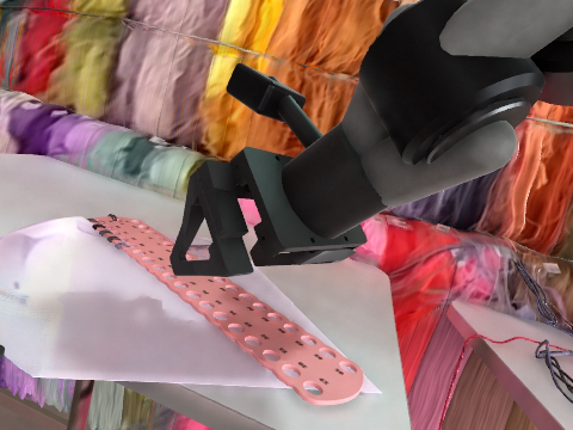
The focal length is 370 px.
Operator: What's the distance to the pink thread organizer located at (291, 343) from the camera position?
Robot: 24.5 centimetres
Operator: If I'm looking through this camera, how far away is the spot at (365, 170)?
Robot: 20.0 centimetres
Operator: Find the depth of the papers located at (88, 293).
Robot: 23.6 centimetres
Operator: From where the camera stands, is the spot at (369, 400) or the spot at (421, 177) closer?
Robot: the spot at (421, 177)
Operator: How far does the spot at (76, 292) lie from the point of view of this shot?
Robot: 23.3 centimetres
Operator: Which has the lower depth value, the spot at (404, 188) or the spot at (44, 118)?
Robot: the spot at (404, 188)
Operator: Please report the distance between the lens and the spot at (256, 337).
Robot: 23.9 centimetres
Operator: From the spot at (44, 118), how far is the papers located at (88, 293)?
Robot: 53.8 centimetres
